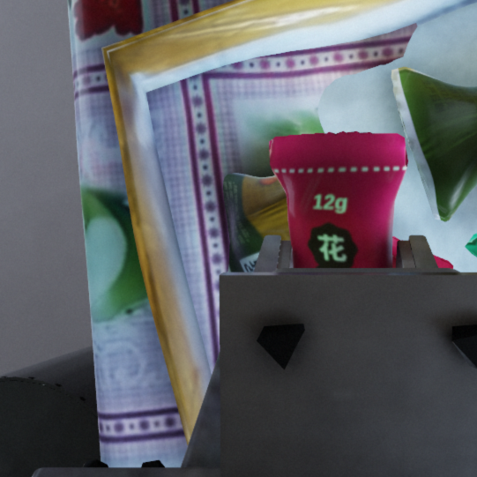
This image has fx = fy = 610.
how far sideways is the green wrapped pouch near (457, 152) from the tool tip
(Unit: meters) -> right by 0.039
Approach-axis distance from fingertips to the green wrapped pouch near (457, 152), please. (Unit: meters) Number only. -> 0.053
What's the tool-frame vertical offset between the gripper's line and the green wrapped pouch near (457, 152) (meters)? -> up by 0.013
